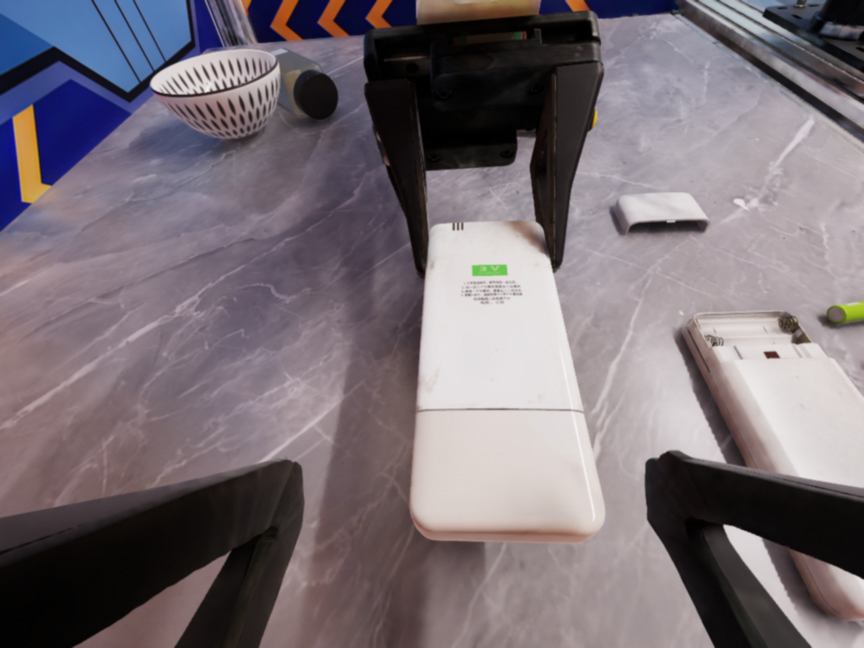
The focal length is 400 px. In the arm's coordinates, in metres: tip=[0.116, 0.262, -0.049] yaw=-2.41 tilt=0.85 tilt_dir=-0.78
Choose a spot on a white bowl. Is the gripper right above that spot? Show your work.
White bowl: at (198, 98)
Spot straight below the gripper: (473, 522)
Gap right in the image ≈ -0.205 m
Gap up in the image ≈ 0.330 m
Image right, in the arm's axes = (cos(yaw), sin(yaw)) = (cos(-2.41), sin(-2.41)) = (-0.744, -0.668)
Image up, in the arm's axes = (-sin(yaw), cos(yaw)) = (0.668, -0.744)
Move = gap right × image right + gap up × image up = -0.205 × (-0.744, -0.668) + 0.330 × (0.668, -0.744) = (0.373, -0.109) m
Target = tip + move = (0.116, 0.262) + (0.373, -0.109) = (0.489, 0.153) m
Distance to move = √(0.373² + (-0.109)²) = 0.389 m
Lined up (within 0.02 m)? 0.389 ≥ 0.02, so no
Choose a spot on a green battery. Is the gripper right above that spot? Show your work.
Green battery: at (838, 317)
Spot straight below the gripper: (473, 522)
Gap right in the image ≈ 0.200 m
Gap up in the image ≈ 0.107 m
Image right, in the arm's axes = (cos(yaw), sin(yaw)) = (cos(-2.41), sin(-2.41)) = (-0.744, -0.668)
Image up, in the arm's axes = (-sin(yaw), cos(yaw)) = (0.668, -0.744)
Move = gap right × image right + gap up × image up = 0.200 × (-0.744, -0.668) + 0.107 × (0.668, -0.744) = (-0.077, -0.213) m
Target = tip + move = (0.116, 0.262) + (-0.077, -0.213) = (0.039, 0.049) m
Distance to move = √((-0.077)² + (-0.213)²) = 0.226 m
Lined up (within 0.02 m)? 0.226 ≥ 0.02, so no
